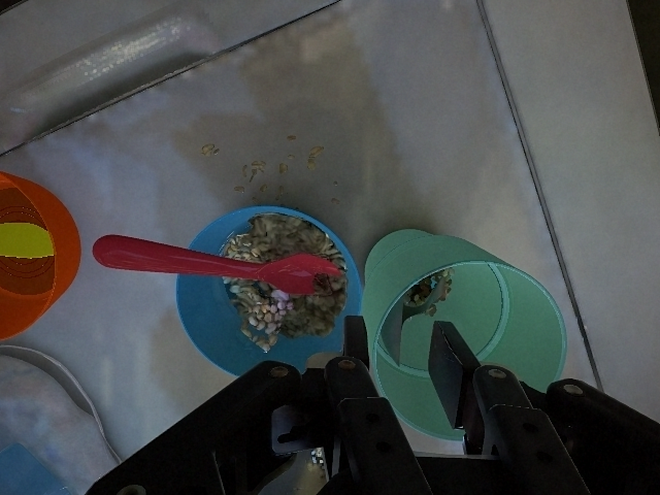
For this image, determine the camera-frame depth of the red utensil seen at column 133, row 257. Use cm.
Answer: Looks like 25.6 cm.
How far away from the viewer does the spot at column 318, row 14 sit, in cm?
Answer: Roughly 29.6 cm.
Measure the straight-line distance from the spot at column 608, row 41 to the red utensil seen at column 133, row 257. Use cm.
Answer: They're about 34.2 cm apart.
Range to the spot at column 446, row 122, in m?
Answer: Somewhere near 0.307 m.
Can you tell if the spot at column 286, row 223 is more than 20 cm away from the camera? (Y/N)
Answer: Y
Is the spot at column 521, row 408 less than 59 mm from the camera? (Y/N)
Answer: N
